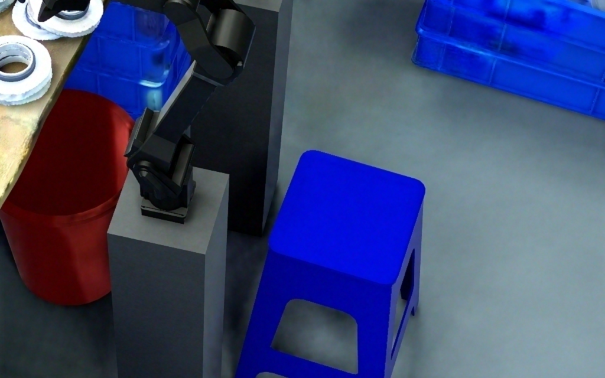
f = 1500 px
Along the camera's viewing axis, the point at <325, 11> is 319 cm out.
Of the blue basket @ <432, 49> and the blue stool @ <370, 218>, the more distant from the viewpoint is the blue basket.
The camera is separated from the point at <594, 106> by 305 cm.
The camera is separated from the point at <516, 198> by 294 cm.
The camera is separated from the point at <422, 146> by 300 cm.
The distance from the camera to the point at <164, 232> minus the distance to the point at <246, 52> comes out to 29 cm.
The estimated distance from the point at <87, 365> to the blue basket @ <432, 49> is 97 cm.
